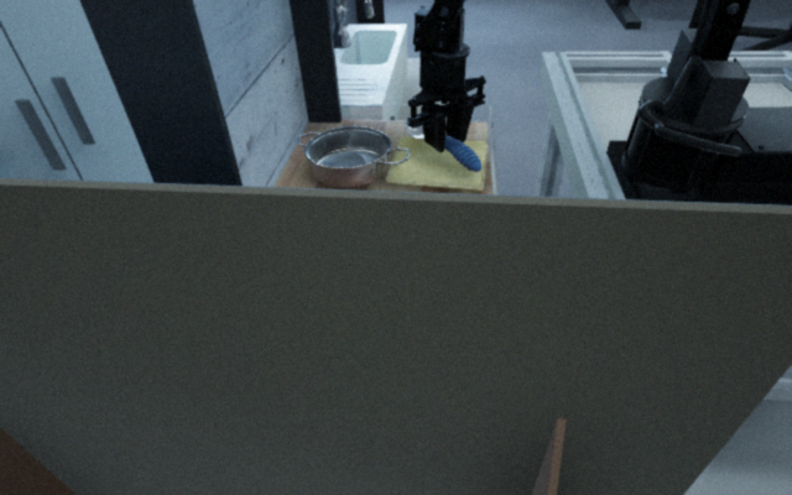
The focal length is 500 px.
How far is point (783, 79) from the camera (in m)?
0.840
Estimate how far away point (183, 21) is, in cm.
29.8
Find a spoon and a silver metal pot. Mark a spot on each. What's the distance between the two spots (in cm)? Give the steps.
Spoon: pixel (460, 150), depth ≈ 54.7 cm
Silver metal pot: pixel (332, 147), depth ≈ 62.0 cm
Difference across the image ≈ 15.0 cm
Depth difference = 62.0 - 54.7 = 7.3 cm
Total distance = sqrt(difference across the image^2 + depth difference^2) = sqrt(15.0^2 + 7.3^2) = 16.7 cm
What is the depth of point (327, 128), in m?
0.677
